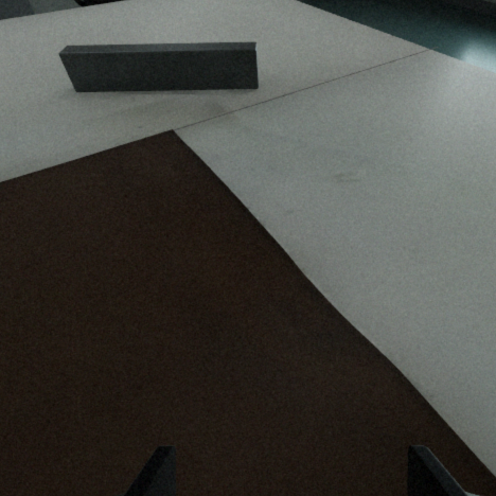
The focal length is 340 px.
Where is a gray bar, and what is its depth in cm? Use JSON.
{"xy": [103, 58], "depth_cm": 55.1}
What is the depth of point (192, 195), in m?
0.405
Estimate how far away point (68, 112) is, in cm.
54.5
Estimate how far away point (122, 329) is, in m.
0.291
